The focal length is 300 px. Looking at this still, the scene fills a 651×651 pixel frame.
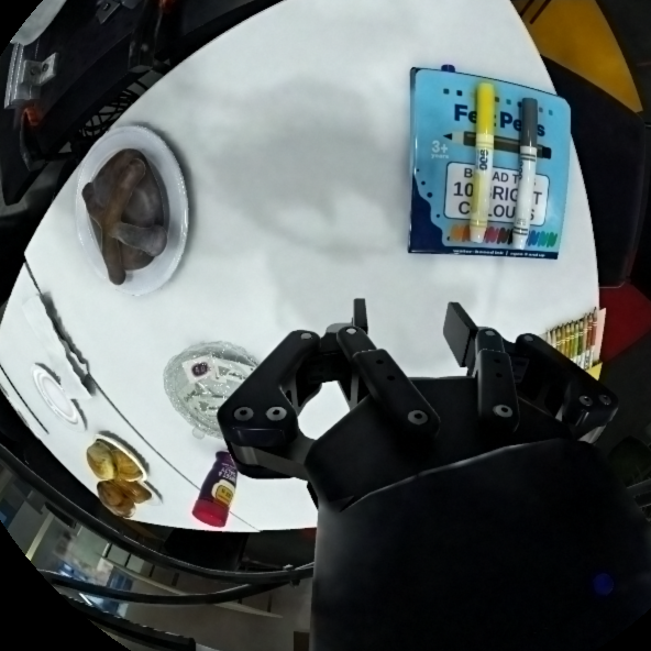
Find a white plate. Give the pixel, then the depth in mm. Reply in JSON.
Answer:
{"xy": [70, 411], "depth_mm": 490}

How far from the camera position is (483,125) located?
17.0 cm

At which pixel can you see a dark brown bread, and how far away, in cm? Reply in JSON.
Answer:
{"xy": [122, 233], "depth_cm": 22.7}

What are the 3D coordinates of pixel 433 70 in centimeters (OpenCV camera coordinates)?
(8.2, -20.5, 16.4)

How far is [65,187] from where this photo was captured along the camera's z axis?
25.7 cm

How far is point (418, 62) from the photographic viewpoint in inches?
6.81

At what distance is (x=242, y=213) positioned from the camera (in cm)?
25.9

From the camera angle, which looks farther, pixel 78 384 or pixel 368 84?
pixel 78 384

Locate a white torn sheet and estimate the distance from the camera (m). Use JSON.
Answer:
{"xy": [70, 382], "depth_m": 0.416}

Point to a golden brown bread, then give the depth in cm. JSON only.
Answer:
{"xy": [98, 455], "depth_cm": 45.5}

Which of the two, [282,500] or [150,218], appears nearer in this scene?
[150,218]

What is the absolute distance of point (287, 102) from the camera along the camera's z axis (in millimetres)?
205

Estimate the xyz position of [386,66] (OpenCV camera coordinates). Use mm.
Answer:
(45, -219, 180)

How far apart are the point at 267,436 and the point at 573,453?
0.238 ft

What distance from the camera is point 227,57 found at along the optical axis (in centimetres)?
18.5

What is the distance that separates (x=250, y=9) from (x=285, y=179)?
0.19 metres

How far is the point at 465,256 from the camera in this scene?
0.26m

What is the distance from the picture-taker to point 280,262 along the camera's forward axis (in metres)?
0.28

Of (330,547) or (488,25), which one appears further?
(488,25)

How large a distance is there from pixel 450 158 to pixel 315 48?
0.16 m

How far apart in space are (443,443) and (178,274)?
30.8 centimetres
